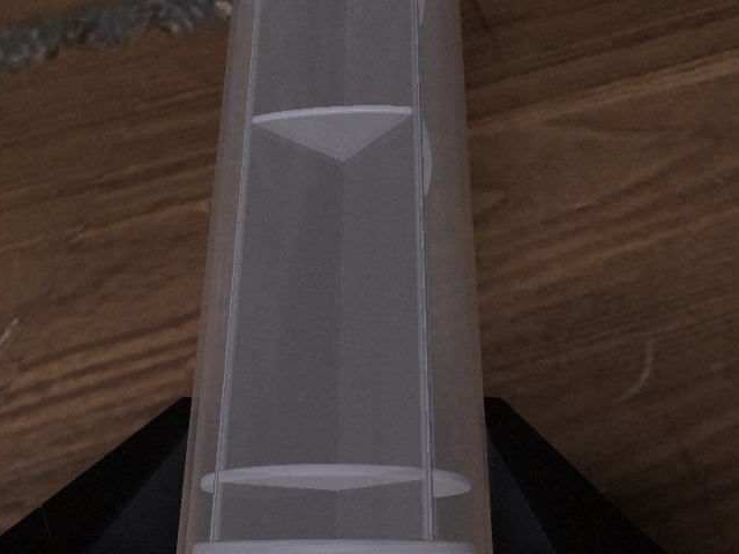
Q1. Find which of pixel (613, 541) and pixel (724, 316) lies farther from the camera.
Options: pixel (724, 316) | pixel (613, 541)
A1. pixel (724, 316)

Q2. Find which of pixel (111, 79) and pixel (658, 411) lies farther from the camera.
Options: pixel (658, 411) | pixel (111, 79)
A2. pixel (111, 79)

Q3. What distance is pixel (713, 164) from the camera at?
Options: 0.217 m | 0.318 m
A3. 0.217 m

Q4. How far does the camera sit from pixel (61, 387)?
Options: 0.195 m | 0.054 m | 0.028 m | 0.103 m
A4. 0.195 m

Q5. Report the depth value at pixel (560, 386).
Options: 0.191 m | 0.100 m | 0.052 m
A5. 0.191 m

